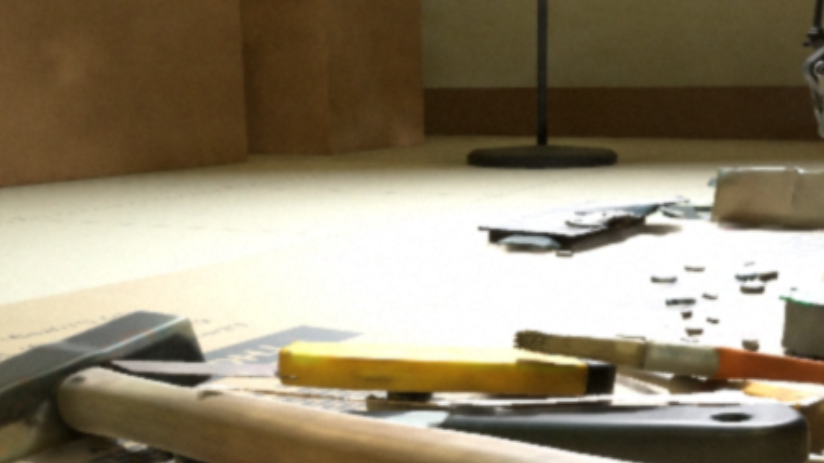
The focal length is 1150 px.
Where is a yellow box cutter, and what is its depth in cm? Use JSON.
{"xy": [415, 361], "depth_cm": 47.3}
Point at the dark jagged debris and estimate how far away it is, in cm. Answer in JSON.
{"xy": [562, 225], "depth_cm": 98.1}
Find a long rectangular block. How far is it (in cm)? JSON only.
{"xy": [750, 188], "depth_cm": 106.2}
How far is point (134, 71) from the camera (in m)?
1.820
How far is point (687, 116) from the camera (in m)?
2.668
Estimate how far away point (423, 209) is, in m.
1.321
